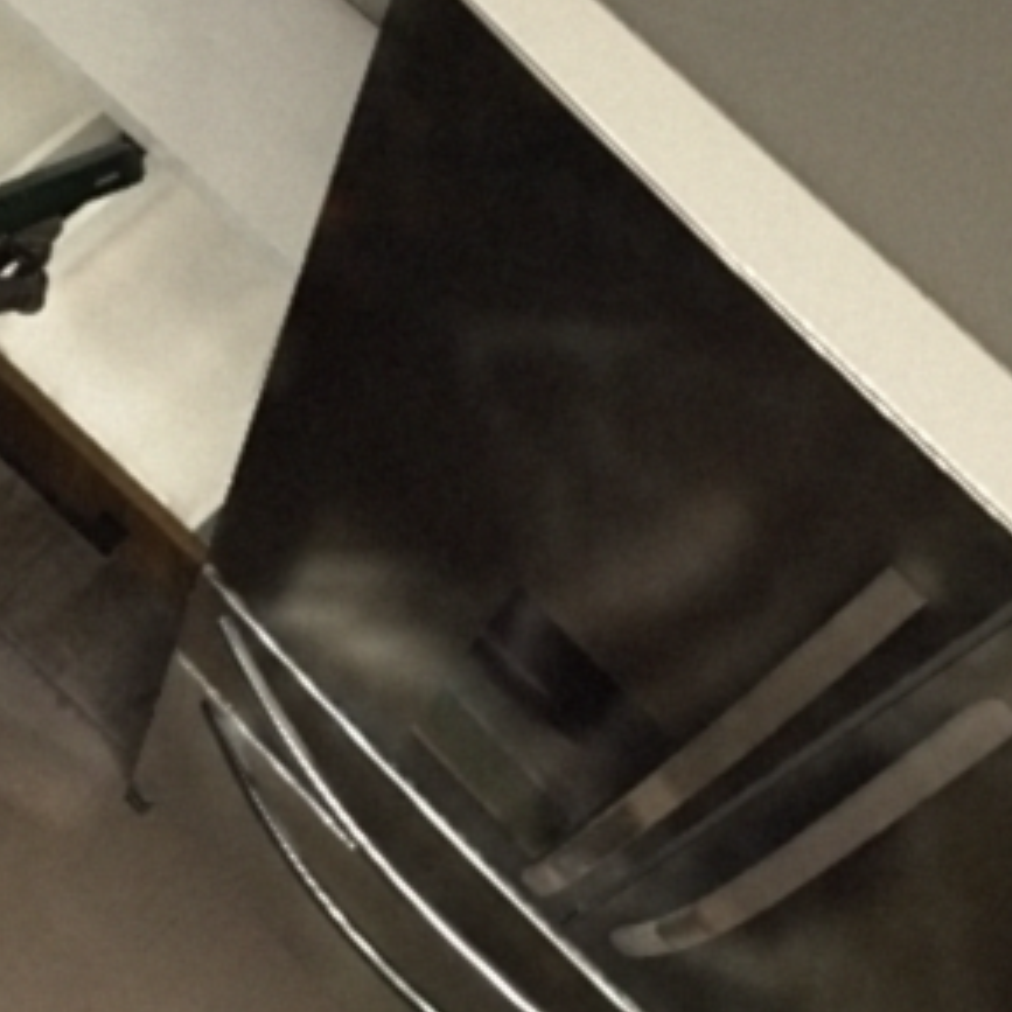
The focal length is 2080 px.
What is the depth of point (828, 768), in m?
1.283
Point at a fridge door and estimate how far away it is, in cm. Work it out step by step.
Pixel: (523, 362)
Endpoints: (315, 227), (852, 714)
Apparent size = √((852 - 315)² + (714 - 227)²) = 725 px
True size ≈ 44.9 cm
Distance = focal length · true size / apparent size = 2080 · 44.9 / 725 = 128.8 cm
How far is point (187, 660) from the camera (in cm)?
212.5
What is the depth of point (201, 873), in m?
2.668
